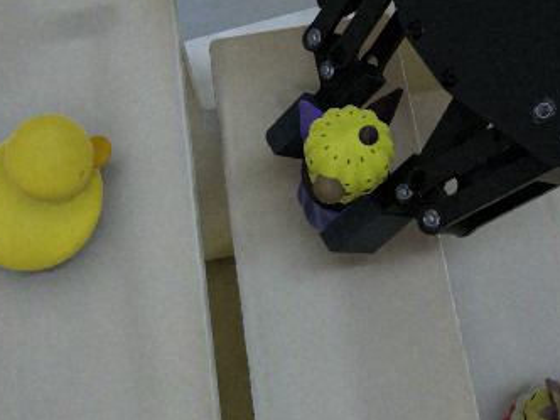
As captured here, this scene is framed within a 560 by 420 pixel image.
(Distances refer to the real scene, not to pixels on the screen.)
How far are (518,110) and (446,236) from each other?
0.151m

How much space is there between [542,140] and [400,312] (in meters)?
0.093

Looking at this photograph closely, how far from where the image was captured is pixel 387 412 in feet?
1.008

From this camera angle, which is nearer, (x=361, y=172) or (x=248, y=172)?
(x=361, y=172)

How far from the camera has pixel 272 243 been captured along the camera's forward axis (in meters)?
0.332

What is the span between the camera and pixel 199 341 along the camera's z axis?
0.851 ft

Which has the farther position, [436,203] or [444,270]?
[444,270]

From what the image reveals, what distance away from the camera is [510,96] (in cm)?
24.7

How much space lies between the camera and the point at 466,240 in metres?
0.391

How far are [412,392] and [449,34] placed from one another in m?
0.108

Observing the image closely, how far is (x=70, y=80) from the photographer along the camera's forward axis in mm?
293

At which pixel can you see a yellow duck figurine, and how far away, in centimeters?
[5, 223], 25.5 centimeters

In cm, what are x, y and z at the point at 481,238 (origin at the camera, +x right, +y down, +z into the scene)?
(7.4, 1.0, 39.1)

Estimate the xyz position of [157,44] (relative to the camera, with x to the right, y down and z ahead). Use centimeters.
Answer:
(-3.4, -4.6, 29.6)

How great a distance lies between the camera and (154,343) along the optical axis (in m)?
0.260

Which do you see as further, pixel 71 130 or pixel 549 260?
pixel 549 260

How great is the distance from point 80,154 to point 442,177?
8.7 cm

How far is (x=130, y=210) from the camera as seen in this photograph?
275 mm
